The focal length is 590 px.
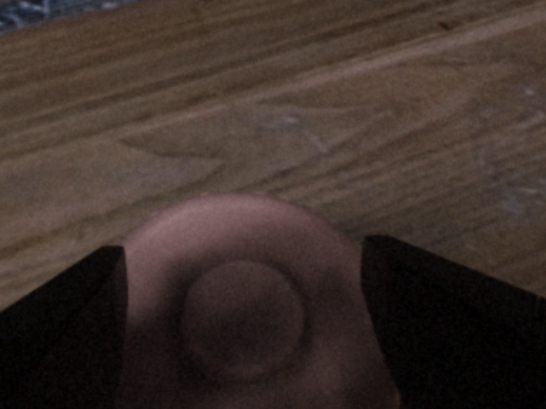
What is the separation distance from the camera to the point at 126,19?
0.24 metres

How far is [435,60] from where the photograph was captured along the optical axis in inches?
9.87

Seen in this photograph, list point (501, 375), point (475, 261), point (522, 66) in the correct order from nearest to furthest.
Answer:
point (501, 375) → point (475, 261) → point (522, 66)

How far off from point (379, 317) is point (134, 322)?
0.186 feet

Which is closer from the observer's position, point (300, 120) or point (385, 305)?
point (385, 305)

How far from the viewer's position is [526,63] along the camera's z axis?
255mm

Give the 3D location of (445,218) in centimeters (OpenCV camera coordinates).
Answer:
(6.0, 0.5, 21.4)

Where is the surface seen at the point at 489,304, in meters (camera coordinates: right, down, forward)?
(0.026, 0.012, 0.075)

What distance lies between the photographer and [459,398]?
0.259ft

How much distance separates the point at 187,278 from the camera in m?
0.14

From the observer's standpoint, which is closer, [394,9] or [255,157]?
[255,157]

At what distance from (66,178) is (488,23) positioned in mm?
191

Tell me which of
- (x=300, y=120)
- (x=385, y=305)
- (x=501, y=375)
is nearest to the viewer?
(x=501, y=375)

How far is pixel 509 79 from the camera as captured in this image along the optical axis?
25.0 centimetres

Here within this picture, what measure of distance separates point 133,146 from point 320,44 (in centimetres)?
9.1

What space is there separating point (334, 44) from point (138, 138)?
0.09 metres

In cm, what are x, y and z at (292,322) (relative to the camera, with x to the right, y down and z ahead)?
(0.4, 2.5, 12.4)

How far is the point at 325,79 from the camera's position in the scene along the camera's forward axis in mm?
240

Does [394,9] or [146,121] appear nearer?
[146,121]

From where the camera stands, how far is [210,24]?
0.814 feet

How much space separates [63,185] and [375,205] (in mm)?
112

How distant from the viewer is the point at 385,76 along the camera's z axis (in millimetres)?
244

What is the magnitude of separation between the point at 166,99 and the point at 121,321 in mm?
145
